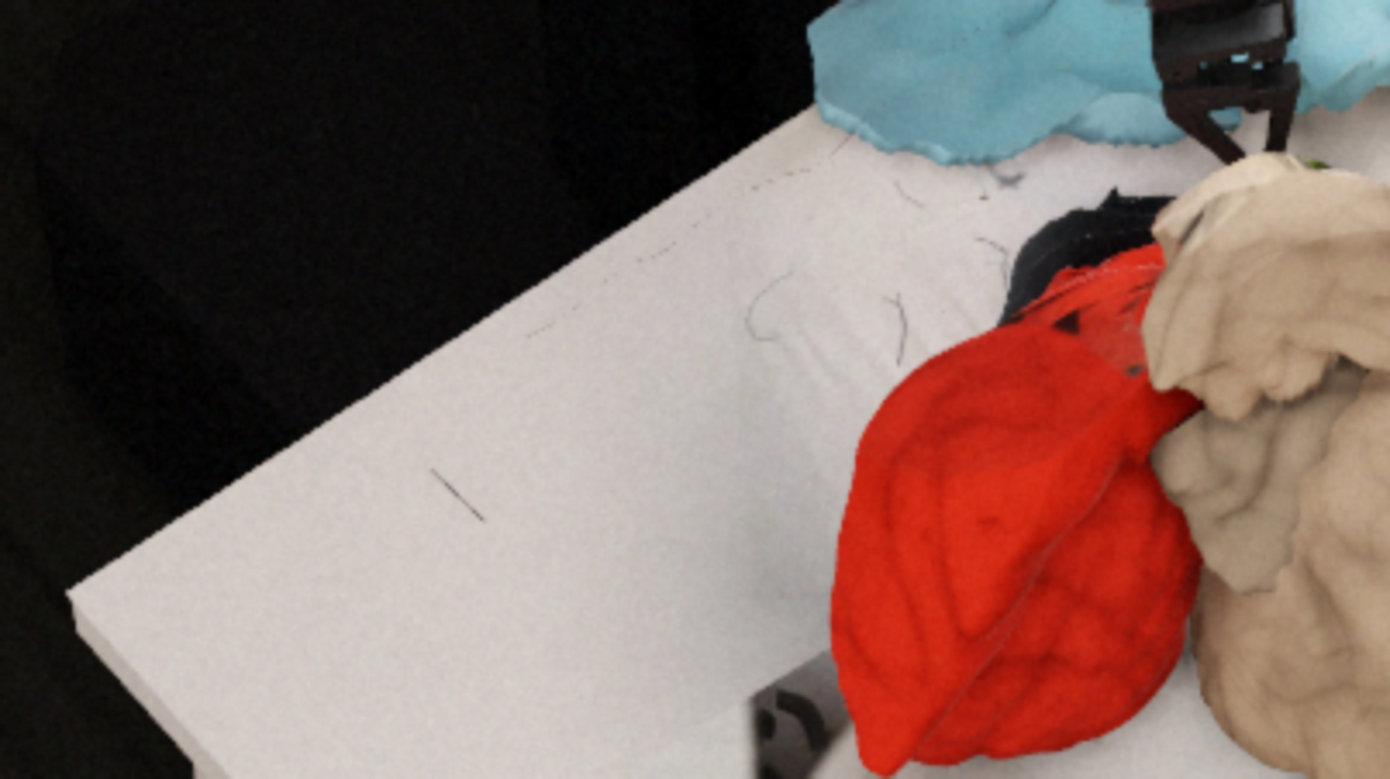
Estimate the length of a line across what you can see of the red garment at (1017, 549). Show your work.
Physical span ≈ 21.3 cm
Opposite edges: (1017, 314), (1017, 758)
Span in the image = 758 - 314 = 444 px
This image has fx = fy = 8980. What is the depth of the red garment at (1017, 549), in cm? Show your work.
Distance = focal length * physical span / span in the image = 8980 * 21.3 / 444 = 430.8 cm
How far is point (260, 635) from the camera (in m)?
4.320
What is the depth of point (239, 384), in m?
5.098
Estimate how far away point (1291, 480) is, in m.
4.214
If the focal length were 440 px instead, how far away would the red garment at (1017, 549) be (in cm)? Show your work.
Distance = focal length * physical span / span in the image = 440 * 21.3 / 444 = 21.1 cm
